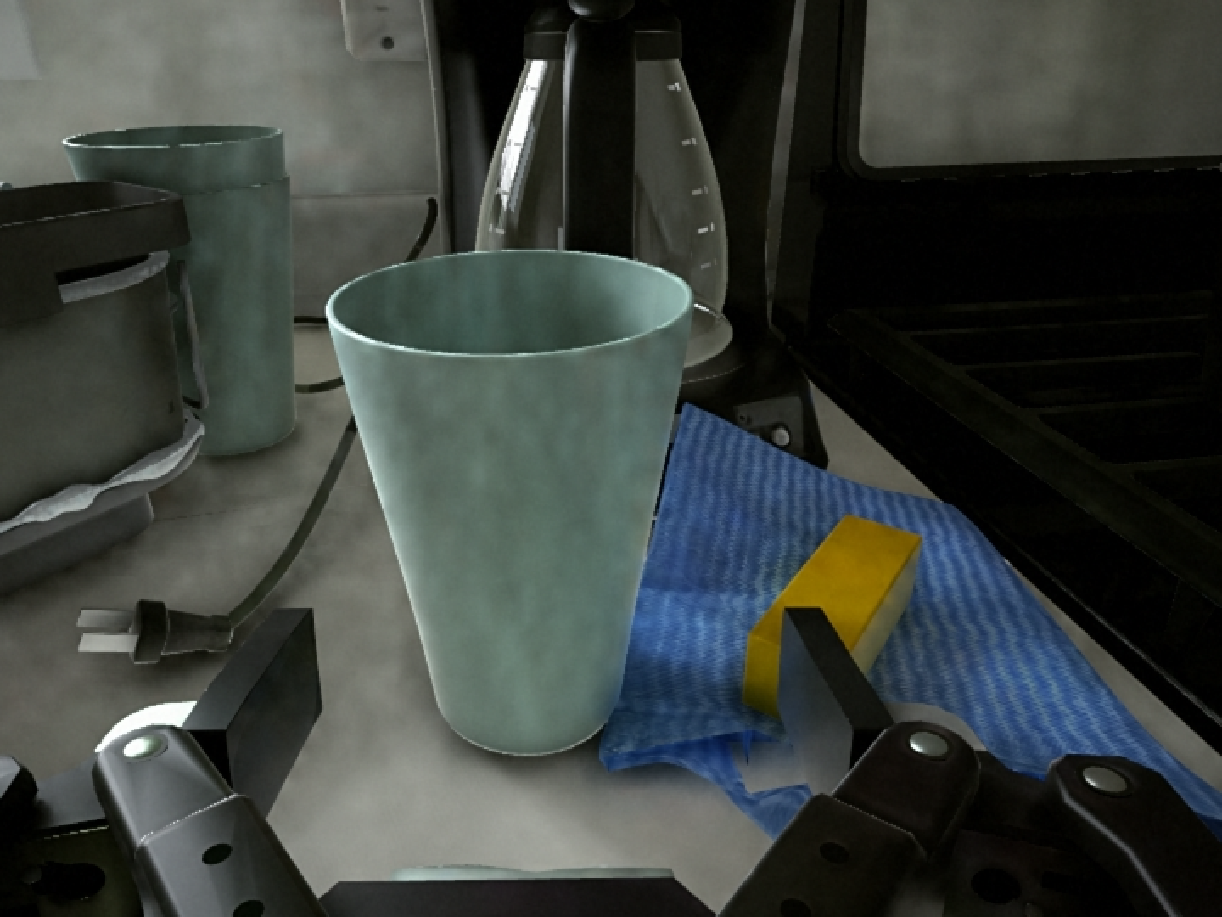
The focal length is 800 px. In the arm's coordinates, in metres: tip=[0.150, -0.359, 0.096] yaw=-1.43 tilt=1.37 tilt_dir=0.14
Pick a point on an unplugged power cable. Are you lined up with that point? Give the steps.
Unplugged power cable: pixel (167, 625)
Spot straight below the gripper: (555, 876)
Gap right in the picture ≈ -0.121 m
Gap up in the picture ≈ 0.071 m
Picture right, in the arm's axes = (cos(yaw), sin(yaw)) = (cos(-1.43), sin(-1.43)) = (0.140, -0.990)
Picture up, in the arm's axes = (-sin(yaw), cos(yaw)) = (0.990, 0.140)
Move = gap right × picture right + gap up × picture up = -0.121 × (0.140, -0.990) + 0.071 × (0.990, 0.140) = (0.053, 0.130) m
Goal = tip + move = (0.150, -0.359) + (0.053, 0.130) = (0.203, -0.229) m
Distance to move = √(0.053² + 0.130²) = 0.140 m
Lined up (within 0.02 m)? 0.140 ≥ 0.02, so no
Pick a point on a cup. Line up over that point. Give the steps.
Cup: pixel (510, 484)
Spot straight below the gripper: (555, 876)
Gap right in the picture ≈ -0.008 m
Gap up in the picture ≈ 0.022 m
Picture right, in the arm's axes = (cos(yaw), sin(yaw)) = (cos(-1.43), sin(-1.43)) = (0.140, -0.990)
Picture up, in the arm's axes = (-sin(yaw), cos(yaw)) = (0.990, 0.140)
Move = gap right × picture right + gap up × picture up = -0.008 × (0.140, -0.990) + 0.022 × (0.990, 0.140) = (0.021, 0.011) m
Goal = tip + move = (0.150, -0.359) + (0.021, 0.011) = (0.171, -0.348) m
Distance to move = √(0.021² + 0.011²) = 0.024 m
Lined up before moving (within 0.02 m)? 0.024 ≥ 0.02, so no
